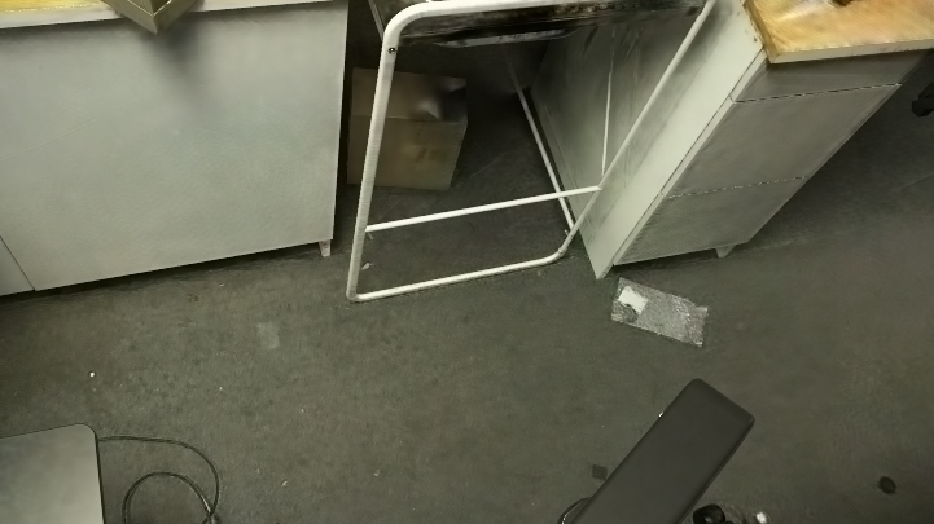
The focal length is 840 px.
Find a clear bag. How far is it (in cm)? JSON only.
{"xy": [675, 321], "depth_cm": 214.2}
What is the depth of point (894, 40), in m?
1.41
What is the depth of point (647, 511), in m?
0.33
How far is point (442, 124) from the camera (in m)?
1.90
